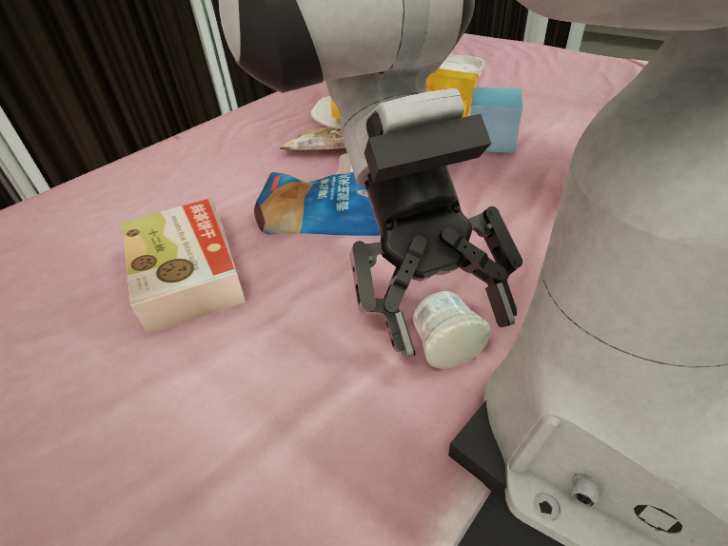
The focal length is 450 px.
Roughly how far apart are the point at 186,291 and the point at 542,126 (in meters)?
0.61

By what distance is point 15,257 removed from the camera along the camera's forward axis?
0.56 metres

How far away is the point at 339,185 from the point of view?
57.3 cm

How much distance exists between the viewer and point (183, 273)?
1.474 ft

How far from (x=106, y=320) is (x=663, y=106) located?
49.5cm

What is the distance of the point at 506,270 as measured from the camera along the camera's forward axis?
398 mm

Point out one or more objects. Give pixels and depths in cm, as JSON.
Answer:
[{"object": "small white jar", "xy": [475, 334], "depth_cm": 37.8}, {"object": "brown snack bag", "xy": [322, 142], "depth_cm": 68.7}]

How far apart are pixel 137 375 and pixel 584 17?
1.405 feet

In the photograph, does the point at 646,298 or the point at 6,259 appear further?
the point at 6,259

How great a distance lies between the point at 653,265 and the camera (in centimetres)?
18.3

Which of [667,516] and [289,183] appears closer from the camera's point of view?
[667,516]

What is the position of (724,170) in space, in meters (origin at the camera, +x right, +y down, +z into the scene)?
(0.129, -0.037, 0.162)

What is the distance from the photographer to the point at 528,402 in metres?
0.28

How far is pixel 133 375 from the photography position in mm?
412

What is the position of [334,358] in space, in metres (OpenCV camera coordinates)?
(-0.027, 0.078, 0.413)

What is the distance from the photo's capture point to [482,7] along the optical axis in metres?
1.49

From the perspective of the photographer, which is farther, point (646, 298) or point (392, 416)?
point (392, 416)

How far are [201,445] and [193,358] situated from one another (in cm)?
9.2
